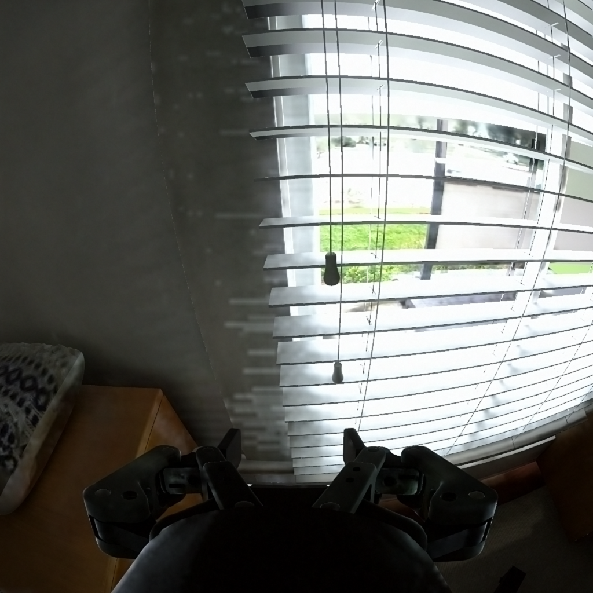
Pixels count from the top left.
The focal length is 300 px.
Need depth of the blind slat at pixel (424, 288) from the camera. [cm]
Approximately 33.0 centimetres.
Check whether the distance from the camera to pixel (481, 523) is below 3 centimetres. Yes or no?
No.
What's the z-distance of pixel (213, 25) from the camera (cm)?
Approximately 21.4 centimetres.
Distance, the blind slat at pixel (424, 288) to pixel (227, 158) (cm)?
Approximately 27.1 centimetres.
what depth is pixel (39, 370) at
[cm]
Approximately 39.4 centimetres.
